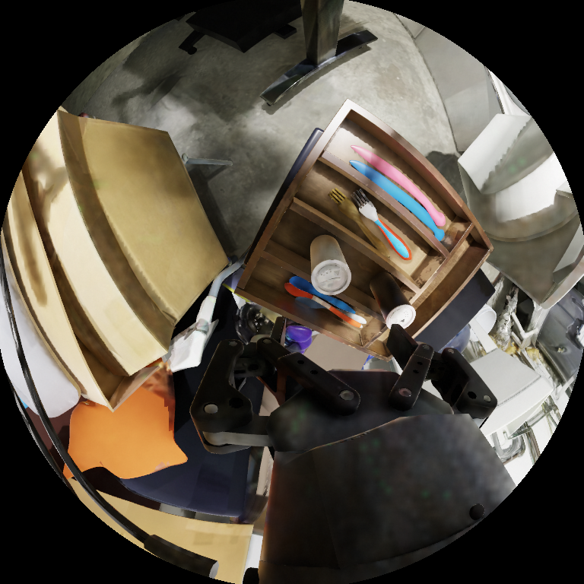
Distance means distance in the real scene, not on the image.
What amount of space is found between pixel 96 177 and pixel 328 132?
1.194ft

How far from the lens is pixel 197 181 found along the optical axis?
33.80 inches

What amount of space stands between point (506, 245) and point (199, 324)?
64.8 centimetres

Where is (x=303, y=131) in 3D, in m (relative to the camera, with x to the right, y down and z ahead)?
(0.048, -0.706, 0.706)

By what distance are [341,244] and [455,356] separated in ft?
0.702

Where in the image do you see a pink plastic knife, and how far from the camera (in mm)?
(402, 179), 214 mm

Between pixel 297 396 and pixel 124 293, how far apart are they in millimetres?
269

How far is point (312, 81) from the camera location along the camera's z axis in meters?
0.563

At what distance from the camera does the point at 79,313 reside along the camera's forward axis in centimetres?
19.8

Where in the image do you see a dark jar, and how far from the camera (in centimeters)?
[391,293], 24.7 centimeters

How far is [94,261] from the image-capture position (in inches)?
6.85

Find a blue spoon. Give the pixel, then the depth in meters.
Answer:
[306,284], 0.312 meters

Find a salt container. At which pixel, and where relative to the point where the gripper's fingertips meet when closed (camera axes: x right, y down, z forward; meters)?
(337, 275), offset (0.009, -0.045, 0.040)

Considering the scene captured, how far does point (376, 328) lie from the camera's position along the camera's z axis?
321 millimetres

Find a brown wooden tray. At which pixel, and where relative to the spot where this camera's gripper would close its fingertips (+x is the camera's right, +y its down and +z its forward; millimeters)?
(309, 192), offset (-16, -155, 72)

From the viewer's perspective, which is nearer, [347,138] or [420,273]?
[347,138]

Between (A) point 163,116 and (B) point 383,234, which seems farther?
(A) point 163,116

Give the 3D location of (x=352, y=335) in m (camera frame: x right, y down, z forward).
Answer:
(0.104, 0.075, 0.338)

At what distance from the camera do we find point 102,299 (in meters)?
0.195

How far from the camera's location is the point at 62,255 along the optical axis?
0.499ft

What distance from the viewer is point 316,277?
213mm
